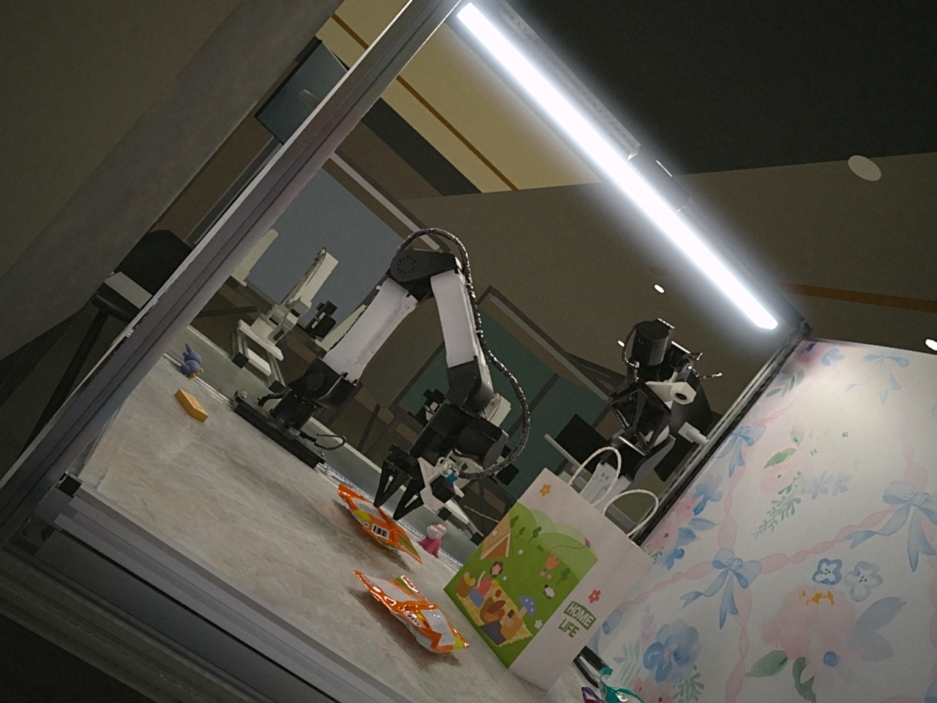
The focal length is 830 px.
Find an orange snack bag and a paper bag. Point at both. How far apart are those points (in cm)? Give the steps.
Orange snack bag: at (398, 603), depth ≈ 101.3 cm
Paper bag: at (572, 562), depth ≈ 126.6 cm
Difference in the image plane ≈ 24.5 cm
Depth difference = 126.6 − 101.3 = 25.3 cm
Total distance = √(difference in the image plane² + depth difference²) = √(24.5² + 25.3²) = 35.2 cm
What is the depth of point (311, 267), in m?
2.252
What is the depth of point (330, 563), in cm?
105.0
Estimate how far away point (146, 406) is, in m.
1.074
